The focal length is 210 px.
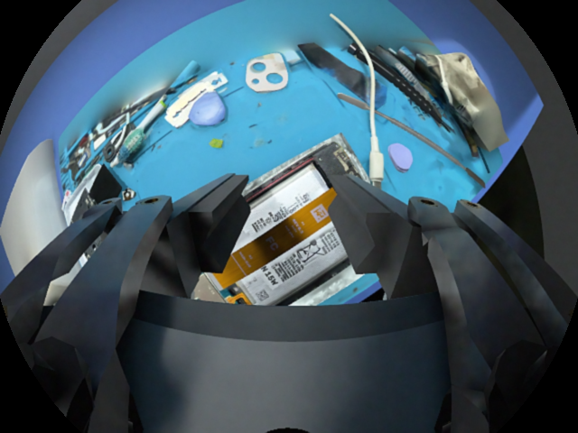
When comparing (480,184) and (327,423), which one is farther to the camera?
(480,184)

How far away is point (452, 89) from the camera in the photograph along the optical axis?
116mm

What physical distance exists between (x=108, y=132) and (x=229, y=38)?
5.47 inches

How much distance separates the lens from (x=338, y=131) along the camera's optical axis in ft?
0.44

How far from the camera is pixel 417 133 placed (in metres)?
0.13

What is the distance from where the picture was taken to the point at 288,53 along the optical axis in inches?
5.27

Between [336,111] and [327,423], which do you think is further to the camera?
[336,111]

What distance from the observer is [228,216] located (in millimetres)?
83

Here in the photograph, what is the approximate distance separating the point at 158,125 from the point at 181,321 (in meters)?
0.17

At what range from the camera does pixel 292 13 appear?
0.13 meters

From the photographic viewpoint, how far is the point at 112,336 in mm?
11

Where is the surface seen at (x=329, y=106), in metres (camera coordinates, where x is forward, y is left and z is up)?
(0.135, -0.029, 0.080)

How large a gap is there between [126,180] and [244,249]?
0.12 m

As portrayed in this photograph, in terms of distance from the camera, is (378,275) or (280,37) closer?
(378,275)

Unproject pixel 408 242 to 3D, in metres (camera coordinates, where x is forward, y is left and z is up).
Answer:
(0.044, -0.029, -0.006)

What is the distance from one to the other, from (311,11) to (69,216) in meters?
0.32

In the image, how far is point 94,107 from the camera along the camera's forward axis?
0.417 ft
